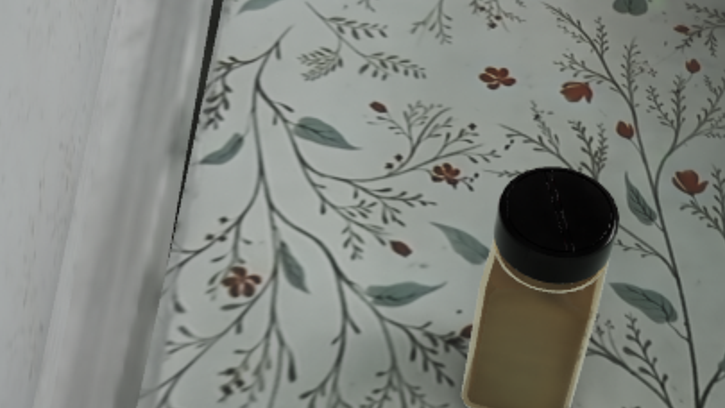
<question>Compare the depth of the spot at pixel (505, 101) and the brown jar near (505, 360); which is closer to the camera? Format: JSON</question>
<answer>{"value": "brown jar near (505, 360)"}</answer>
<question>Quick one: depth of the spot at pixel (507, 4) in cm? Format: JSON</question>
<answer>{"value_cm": 69.0}</answer>
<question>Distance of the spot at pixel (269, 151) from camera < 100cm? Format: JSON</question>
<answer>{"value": true}</answer>
